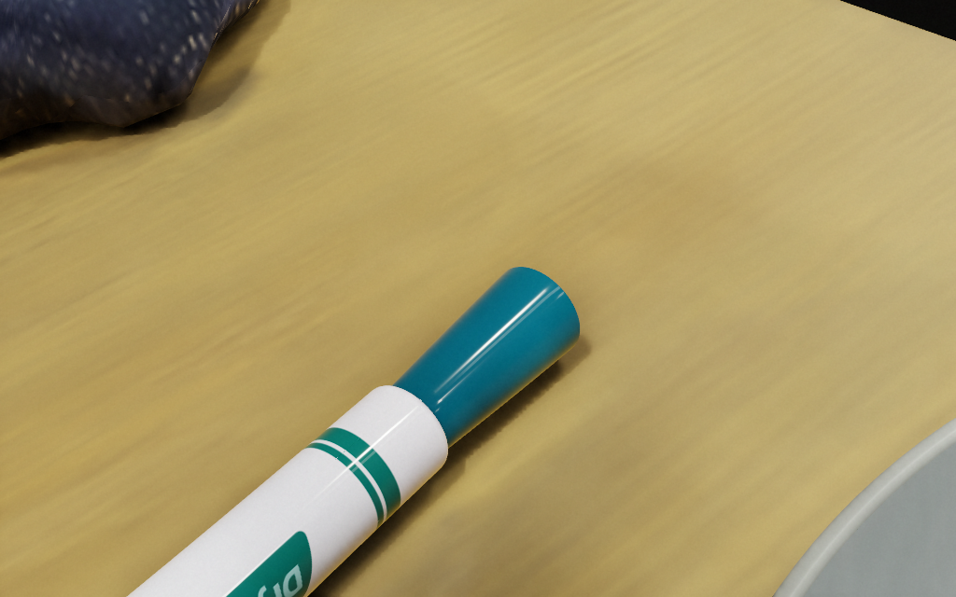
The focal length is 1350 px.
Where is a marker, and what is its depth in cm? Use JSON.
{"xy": [345, 496], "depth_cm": 20.1}
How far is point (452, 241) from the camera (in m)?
0.274
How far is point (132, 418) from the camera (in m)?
0.242
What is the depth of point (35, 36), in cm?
29.7
